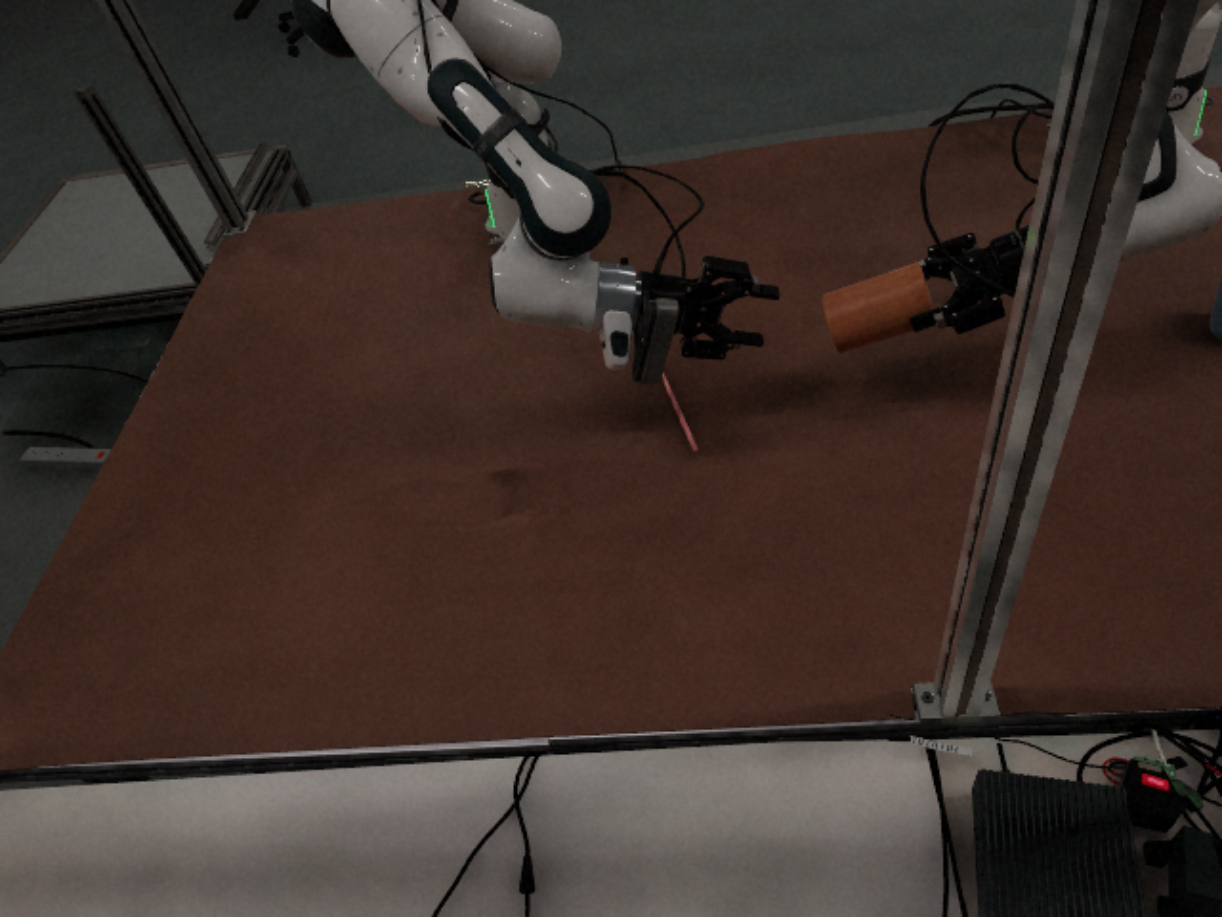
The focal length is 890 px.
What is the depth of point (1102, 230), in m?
0.49
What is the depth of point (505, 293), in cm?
106.8
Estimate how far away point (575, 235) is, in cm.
98.5
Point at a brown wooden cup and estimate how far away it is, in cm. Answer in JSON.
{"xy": [846, 316], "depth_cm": 112.9}
